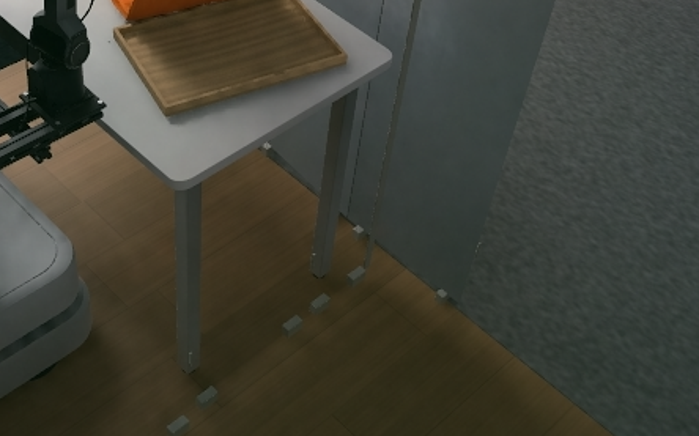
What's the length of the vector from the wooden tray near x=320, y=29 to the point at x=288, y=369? 3 feet
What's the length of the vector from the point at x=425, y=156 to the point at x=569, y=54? 4 feet
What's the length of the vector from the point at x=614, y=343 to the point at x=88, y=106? 5 feet
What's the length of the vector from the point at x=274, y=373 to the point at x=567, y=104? 5 feet
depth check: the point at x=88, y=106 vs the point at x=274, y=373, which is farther the point at x=274, y=373
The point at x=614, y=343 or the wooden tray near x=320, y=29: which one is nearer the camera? the wooden tray near x=320, y=29
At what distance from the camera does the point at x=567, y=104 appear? 11 feet
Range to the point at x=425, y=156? 8 feet
